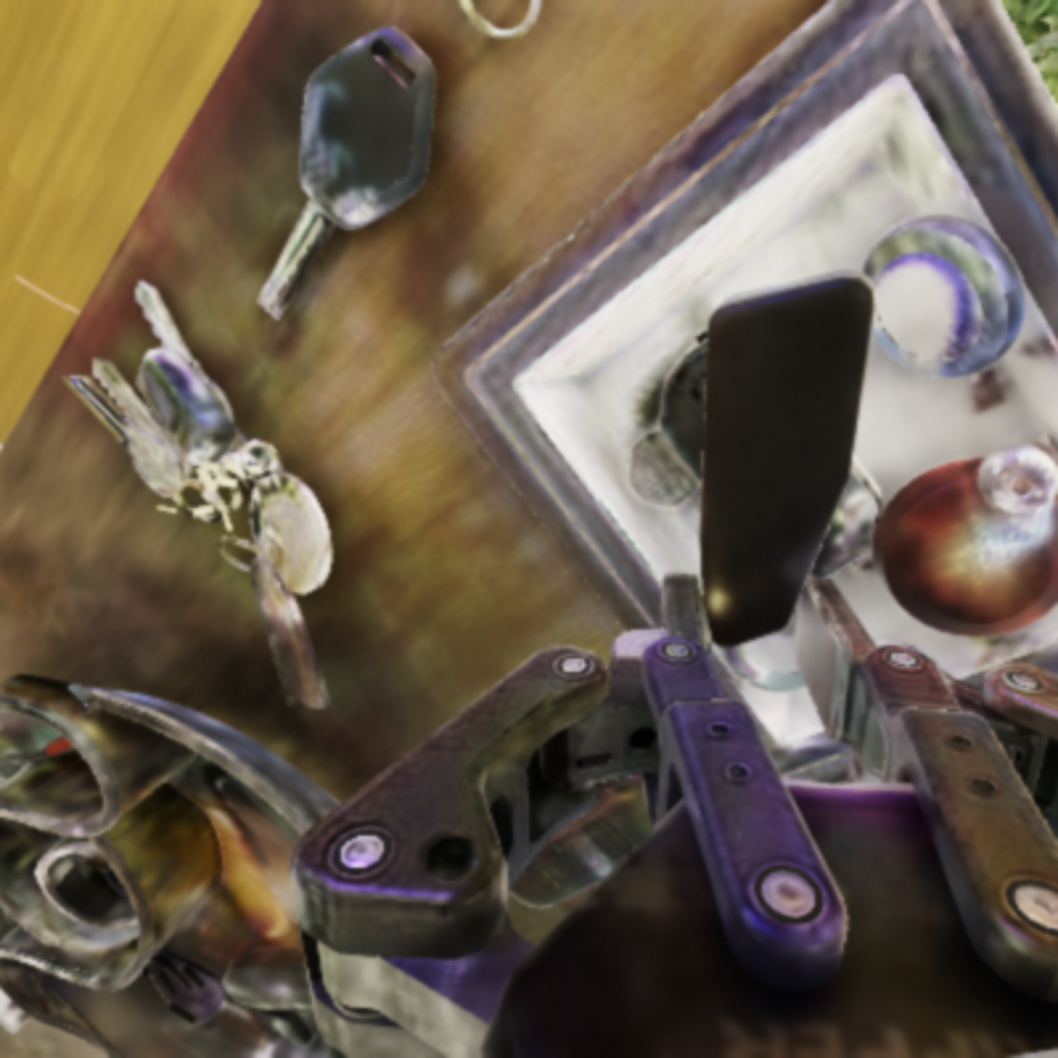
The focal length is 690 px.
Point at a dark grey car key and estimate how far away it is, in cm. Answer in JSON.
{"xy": [355, 109], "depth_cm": 17.4}
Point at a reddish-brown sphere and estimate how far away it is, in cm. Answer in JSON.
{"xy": [1014, 543], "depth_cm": 15.6}
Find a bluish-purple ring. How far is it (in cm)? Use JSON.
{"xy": [927, 279], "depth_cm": 14.6}
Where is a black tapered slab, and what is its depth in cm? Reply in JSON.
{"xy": [765, 503], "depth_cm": 14.5}
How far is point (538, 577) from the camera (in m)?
0.232
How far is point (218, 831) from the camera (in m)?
0.327
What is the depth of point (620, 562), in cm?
19.2
